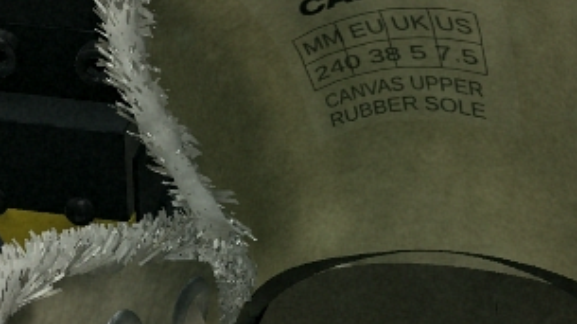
camera-to-point at (186, 239) distance (cm):
24
camera depth of the point at (65, 218) (cm):
24
the point at (14, 133) distance to camera (cm):
24
the point at (57, 273) distance from lens (cm):
23
estimated depth of the point at (203, 31) (cm):
23
distance between the point at (186, 239) and the point at (203, 31) (cm):
3
more distant of the point at (146, 103) / the point at (536, 143):
point at (536, 143)
d(the point at (14, 133), the point at (146, 103)) (cm):
3
